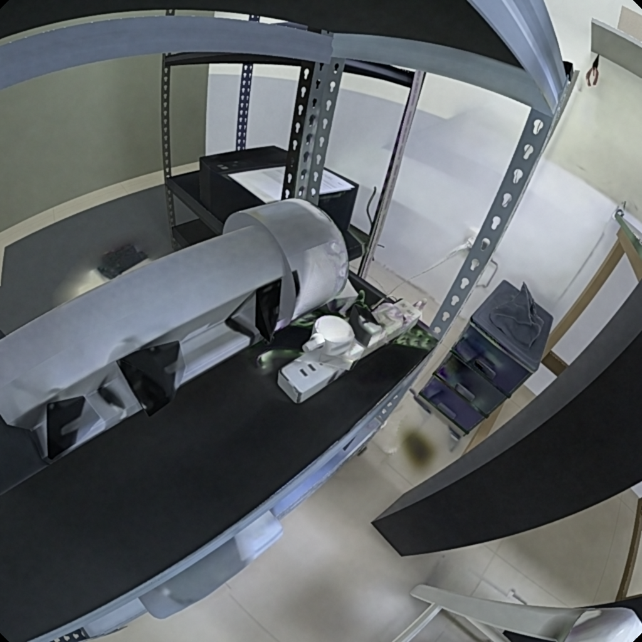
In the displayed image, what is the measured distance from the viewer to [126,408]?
0.29 meters

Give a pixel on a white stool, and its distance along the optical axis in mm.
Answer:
(488,613), 307 mm

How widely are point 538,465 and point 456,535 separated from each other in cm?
28.5

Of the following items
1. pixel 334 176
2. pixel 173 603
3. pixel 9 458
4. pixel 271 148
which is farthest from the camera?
pixel 271 148

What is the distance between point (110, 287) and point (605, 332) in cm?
56.0

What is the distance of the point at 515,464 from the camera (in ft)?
1.01

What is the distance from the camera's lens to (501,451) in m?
0.33

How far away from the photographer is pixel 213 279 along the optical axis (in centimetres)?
31.8

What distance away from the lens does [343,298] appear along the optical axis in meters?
0.53

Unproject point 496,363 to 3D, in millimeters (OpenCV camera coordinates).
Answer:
(483, 117, 752)

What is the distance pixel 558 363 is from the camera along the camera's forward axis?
2.919 feet

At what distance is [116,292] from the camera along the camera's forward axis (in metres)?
0.26

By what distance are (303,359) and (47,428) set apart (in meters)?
0.33

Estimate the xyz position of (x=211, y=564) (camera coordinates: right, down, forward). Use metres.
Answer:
(-0.174, 0.388, 0.363)

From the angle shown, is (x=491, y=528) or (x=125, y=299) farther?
(x=491, y=528)

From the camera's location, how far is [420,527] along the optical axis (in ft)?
1.74

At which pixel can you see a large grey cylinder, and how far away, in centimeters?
[146,308], 27.2 centimeters

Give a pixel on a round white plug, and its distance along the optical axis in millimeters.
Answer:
(332, 335), 387 millimeters

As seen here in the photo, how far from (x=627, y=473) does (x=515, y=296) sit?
828mm
